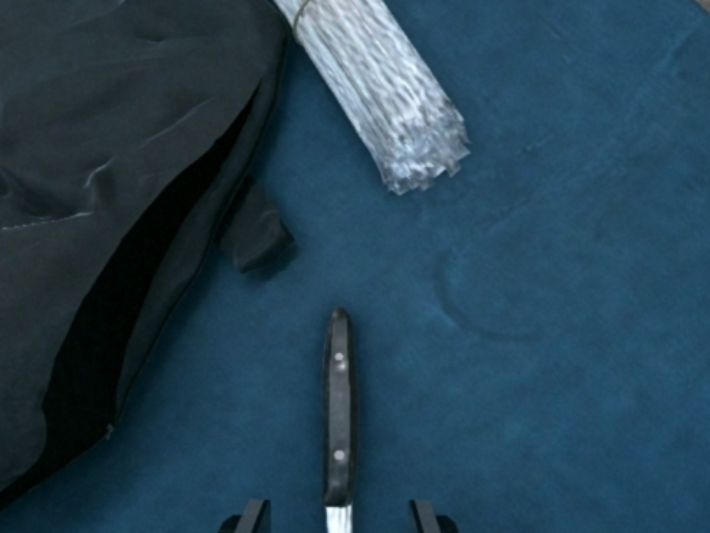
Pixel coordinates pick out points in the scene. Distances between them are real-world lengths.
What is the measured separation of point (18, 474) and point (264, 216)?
6.51 inches

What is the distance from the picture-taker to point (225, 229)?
312 millimetres

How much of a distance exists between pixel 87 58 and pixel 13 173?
0.264 feet

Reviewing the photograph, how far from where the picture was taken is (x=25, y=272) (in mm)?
208

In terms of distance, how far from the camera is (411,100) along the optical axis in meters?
0.281

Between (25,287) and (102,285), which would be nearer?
(25,287)

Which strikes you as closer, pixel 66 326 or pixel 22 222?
pixel 66 326

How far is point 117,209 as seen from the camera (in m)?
0.237

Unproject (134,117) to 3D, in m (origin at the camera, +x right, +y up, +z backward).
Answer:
(-0.110, 0.074, -0.273)

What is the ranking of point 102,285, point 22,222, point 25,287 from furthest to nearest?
point 102,285
point 22,222
point 25,287

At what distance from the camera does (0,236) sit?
217 millimetres

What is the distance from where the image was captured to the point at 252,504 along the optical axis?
17.6 centimetres

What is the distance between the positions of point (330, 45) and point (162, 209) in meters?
0.133

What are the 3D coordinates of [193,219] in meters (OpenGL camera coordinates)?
(-0.085, 0.025, -0.288)

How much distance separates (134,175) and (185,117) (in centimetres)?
4.6

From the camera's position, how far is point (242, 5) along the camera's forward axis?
30.4cm

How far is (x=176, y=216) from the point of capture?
319 millimetres
